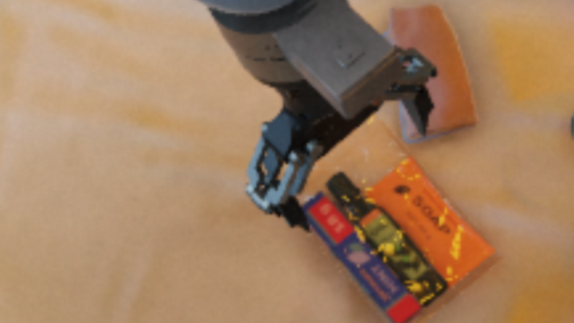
(1) Distance between the surface at (115, 54) and the surface at (207, 244) please
Options: 0.1 m | 0.2 m | 0.3 m
Solution: 0.2 m
(2) does the camera sit more than 0.8 m from the surface at (157, 80)
Options: Yes | No
Solution: Yes
(3) i need the depth for the surface at (115, 54)
Options: 2.1 m | 1.3 m | 0.8 m
Solution: 1.3 m
